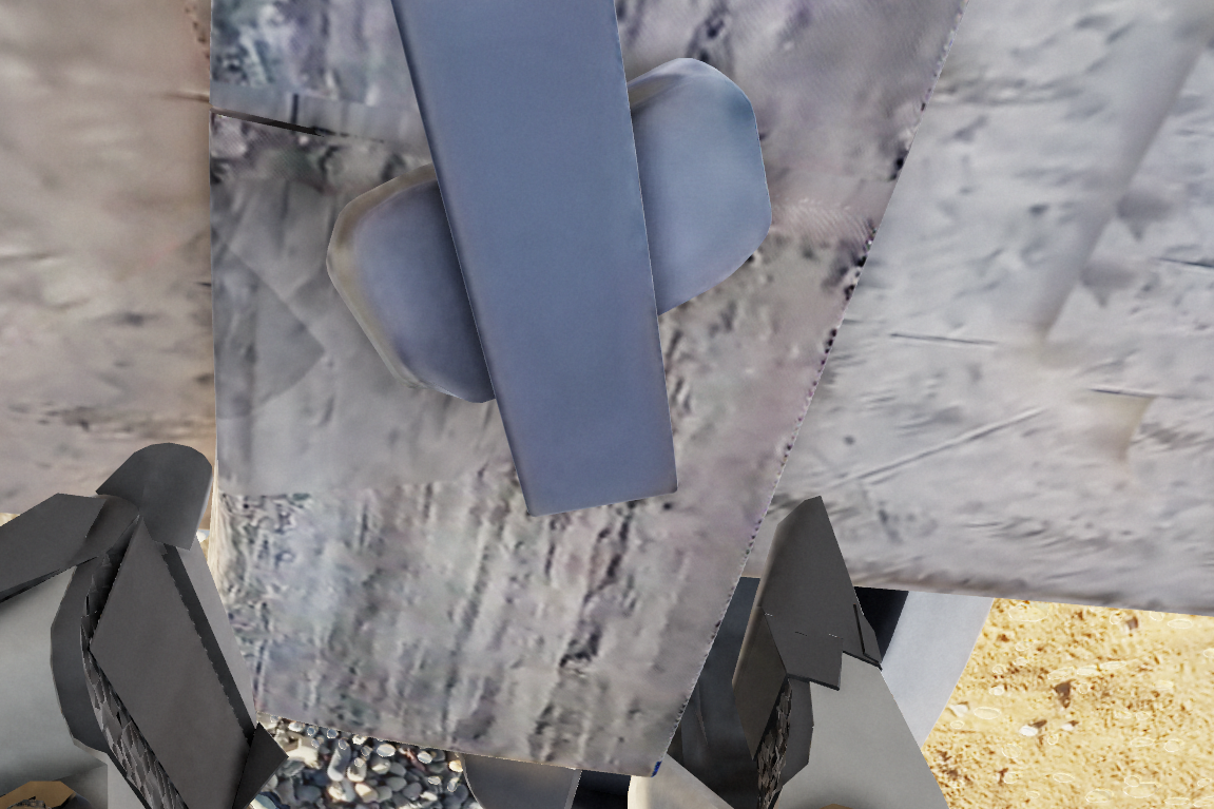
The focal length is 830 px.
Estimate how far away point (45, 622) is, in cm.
7.9
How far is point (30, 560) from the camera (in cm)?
8.2
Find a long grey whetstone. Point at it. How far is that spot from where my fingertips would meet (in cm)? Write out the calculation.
Where the fingertips would meet: at (502, 515), depth ~ 12.8 cm
Long grey whetstone: at (499, 54), depth ~ 18.9 cm
Ahead = object depth - fingertip depth = 18.9 - 12.8 = 6.1 cm
Right of the fingertips ~ -0.3 cm
Down from the fingertips ~ -9.6 cm
Straight-line distance = sqrt(ahead**2 + right**2 + down**2) = sqrt(6.1**2 + (-0.3)**2 + (-9.6)**2) = 11.4 cm
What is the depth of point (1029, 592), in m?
0.385
